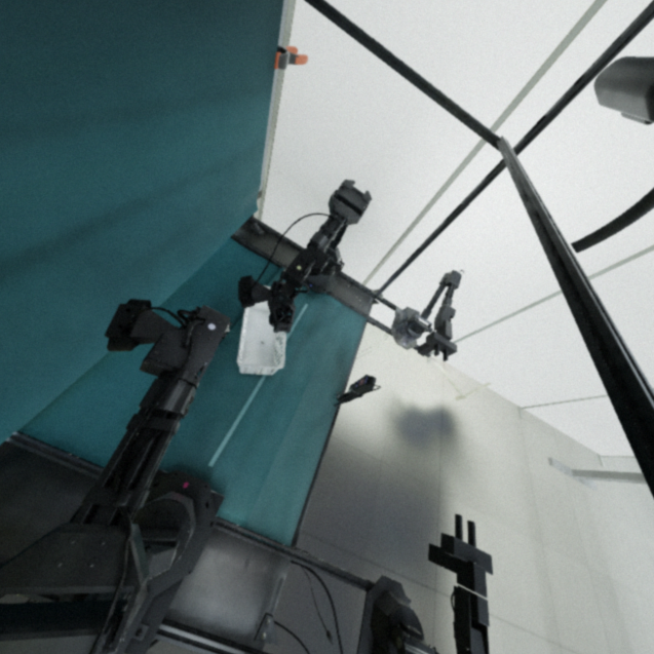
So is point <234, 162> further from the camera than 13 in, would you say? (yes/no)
yes

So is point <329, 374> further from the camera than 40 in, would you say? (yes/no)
no

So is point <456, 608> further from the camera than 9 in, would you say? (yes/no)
yes

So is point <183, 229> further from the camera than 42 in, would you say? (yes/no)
no

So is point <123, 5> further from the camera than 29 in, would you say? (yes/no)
no

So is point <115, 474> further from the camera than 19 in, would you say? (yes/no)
no

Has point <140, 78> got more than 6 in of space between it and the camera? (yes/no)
yes

